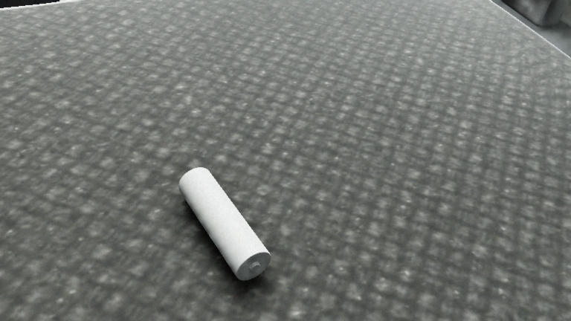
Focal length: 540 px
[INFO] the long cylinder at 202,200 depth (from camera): 20.8 cm
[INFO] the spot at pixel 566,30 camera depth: 111.6 cm
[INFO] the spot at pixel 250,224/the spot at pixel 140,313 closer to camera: the spot at pixel 140,313
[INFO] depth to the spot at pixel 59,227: 21.0 cm
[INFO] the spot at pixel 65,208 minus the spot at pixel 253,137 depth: -4.2 cm
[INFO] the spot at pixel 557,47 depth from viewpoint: 106.2 cm
